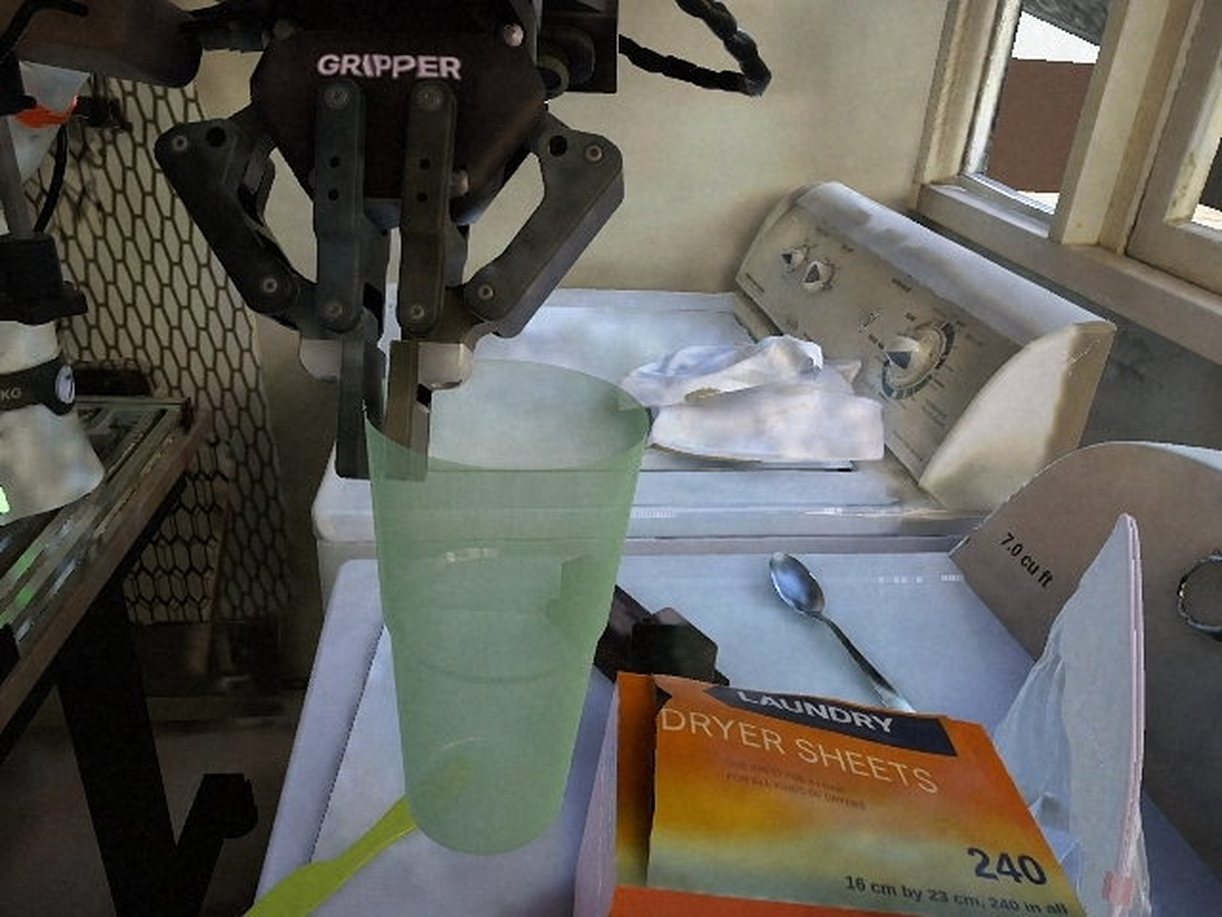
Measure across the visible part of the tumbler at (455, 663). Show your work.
True size ≈ 15.3 cm
Edge pixels: (420, 830), (519, 361)
Size in pixels = √((519 − 420)² + (830 − 361)²) = 479 px
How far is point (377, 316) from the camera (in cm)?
26.1
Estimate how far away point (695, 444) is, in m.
0.882
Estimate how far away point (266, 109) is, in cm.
24.5
